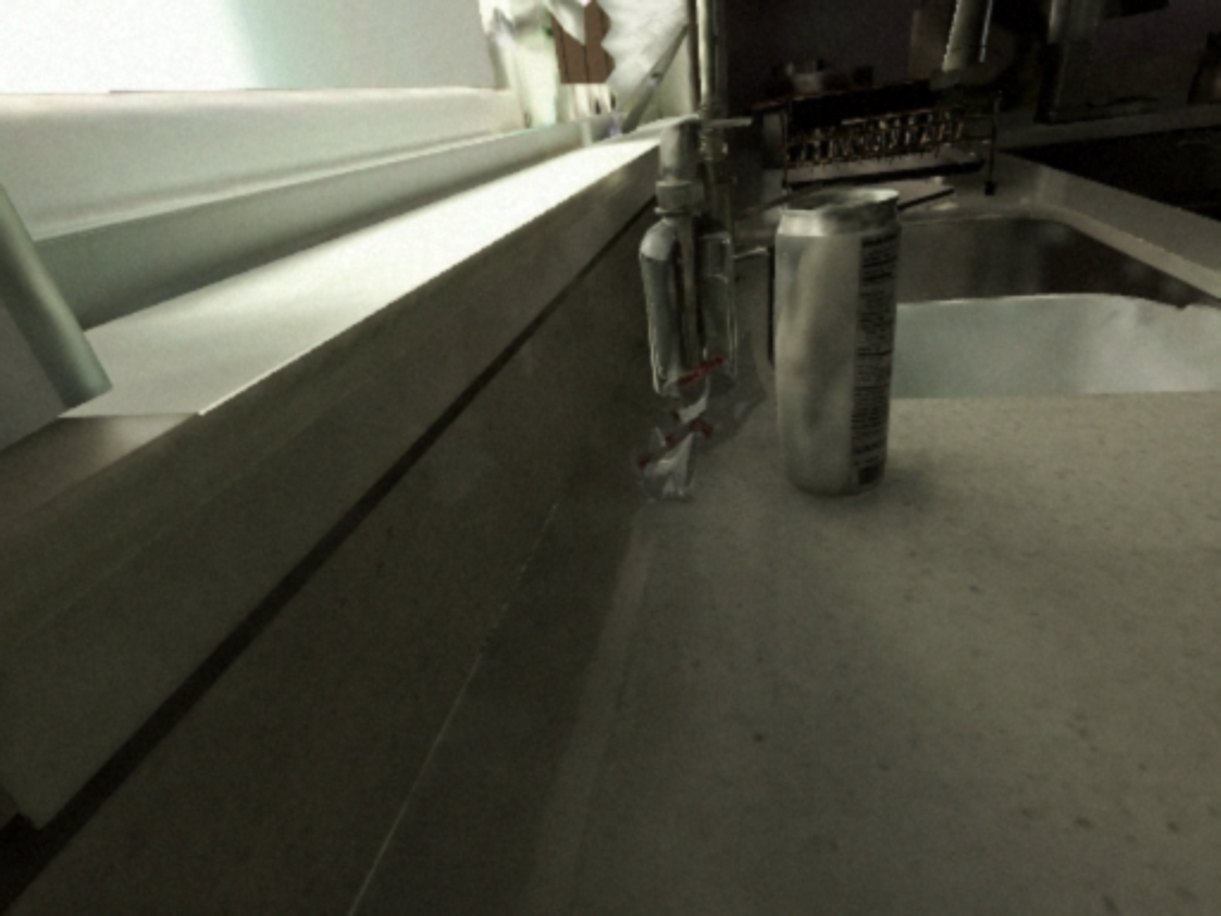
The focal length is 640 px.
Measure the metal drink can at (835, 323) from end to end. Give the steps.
True span ≈ 16.1 cm
Endpoints: (830, 500), (839, 191)
Span in pixels = √((839 - 830)² + (500 - 191)²) = 309 px
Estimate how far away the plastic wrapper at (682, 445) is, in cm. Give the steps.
True span ≈ 11.4 cm
Endpoints: (646, 500), (750, 346)
Span in pixels = √((750 - 646)² + (500 - 346)²) = 186 px
Distance = focal length × true span / span in pixels = 640 × 11.4 / 186 = 39.2 cm
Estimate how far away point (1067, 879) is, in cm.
18.4
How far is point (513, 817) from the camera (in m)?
0.223
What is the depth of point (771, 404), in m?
0.477
